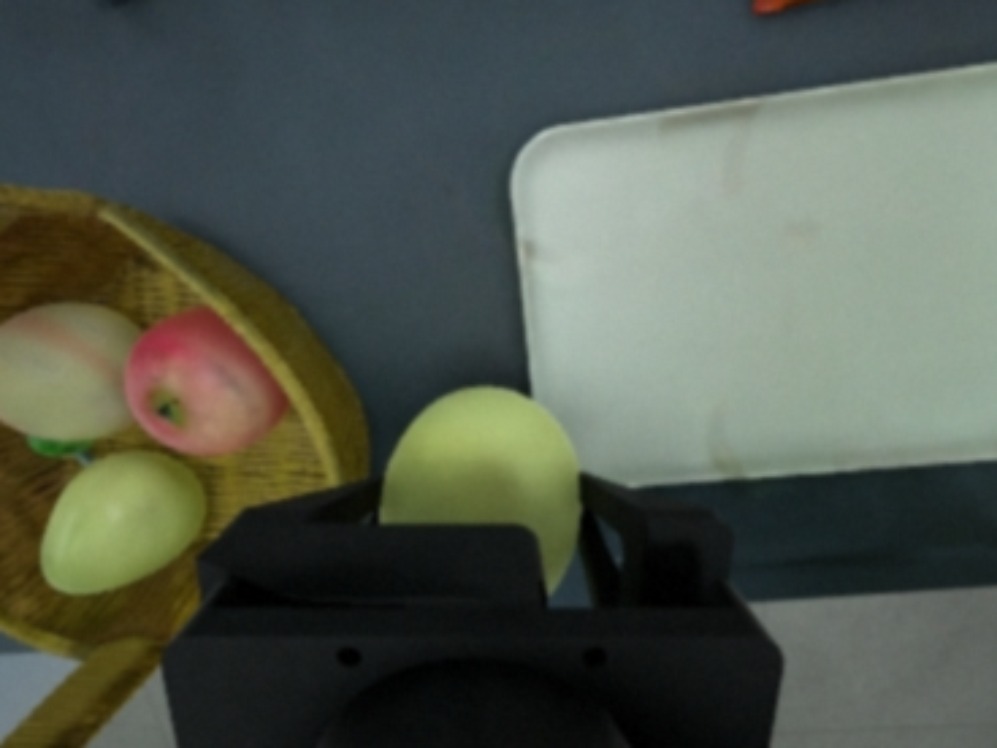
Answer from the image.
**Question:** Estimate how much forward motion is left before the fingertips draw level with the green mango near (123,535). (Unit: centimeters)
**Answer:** around 6.7 cm

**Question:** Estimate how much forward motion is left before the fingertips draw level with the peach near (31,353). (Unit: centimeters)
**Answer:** around 6.2 cm

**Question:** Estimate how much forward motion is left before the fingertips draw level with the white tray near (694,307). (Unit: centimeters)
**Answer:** around 10.8 cm

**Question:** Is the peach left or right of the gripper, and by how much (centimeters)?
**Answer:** left 23.5 cm

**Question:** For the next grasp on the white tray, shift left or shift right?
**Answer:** right

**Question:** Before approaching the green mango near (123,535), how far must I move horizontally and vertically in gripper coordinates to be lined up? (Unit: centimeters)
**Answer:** left 21.2 cm / down 7.1 cm

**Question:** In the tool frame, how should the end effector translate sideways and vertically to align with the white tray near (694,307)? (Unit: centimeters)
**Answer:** right 12.6 cm / up 5.6 cm

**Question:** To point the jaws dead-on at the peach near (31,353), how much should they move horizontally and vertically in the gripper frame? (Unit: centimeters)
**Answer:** left 23.5 cm / up 3.9 cm

